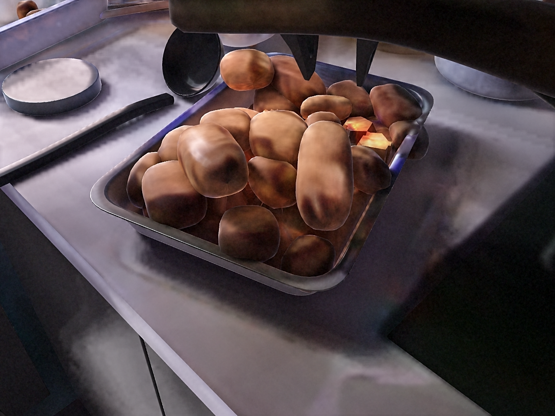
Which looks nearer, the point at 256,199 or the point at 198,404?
the point at 256,199

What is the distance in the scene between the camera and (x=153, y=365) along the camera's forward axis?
0.471 meters

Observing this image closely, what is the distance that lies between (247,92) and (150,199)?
0.625 feet

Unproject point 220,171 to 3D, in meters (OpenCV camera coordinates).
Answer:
(-0.034, -0.022, 0.314)

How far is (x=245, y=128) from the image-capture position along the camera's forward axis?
0.372 m

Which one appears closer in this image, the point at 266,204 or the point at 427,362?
the point at 427,362

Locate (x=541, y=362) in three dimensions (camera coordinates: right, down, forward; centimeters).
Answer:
(15.0, 8.7, 30.1)

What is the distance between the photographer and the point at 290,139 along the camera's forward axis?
359 mm

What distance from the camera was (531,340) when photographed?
0.311 metres

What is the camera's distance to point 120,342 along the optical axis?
0.527 m

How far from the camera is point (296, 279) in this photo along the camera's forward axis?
0.305 metres

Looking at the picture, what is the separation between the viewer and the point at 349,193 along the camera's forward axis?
1.077ft

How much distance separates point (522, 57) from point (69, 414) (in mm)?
1270

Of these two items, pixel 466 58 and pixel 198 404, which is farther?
pixel 198 404

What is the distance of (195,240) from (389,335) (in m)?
0.130

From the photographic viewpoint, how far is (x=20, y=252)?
0.724 metres

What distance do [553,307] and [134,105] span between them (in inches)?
14.73
